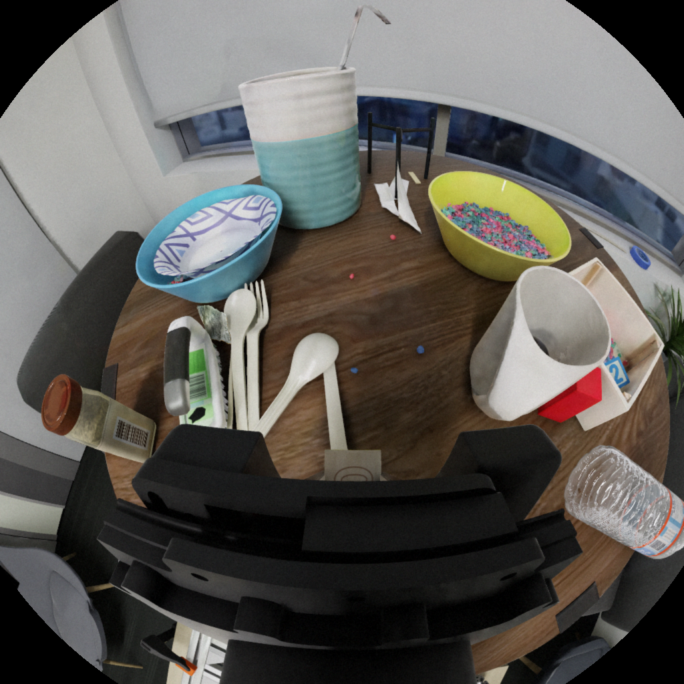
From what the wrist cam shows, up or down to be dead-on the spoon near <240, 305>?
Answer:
up
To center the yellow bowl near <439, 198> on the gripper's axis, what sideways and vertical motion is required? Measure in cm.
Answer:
right: 10.7 centimeters and up: 17.3 centimeters
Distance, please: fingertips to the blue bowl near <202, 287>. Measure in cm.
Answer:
20.1 centimeters
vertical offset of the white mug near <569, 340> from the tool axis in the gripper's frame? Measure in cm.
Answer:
up: 6.2 centimeters
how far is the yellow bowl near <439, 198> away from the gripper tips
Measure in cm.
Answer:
31.0 centimeters
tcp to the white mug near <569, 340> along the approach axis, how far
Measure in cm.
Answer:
5.8 centimeters
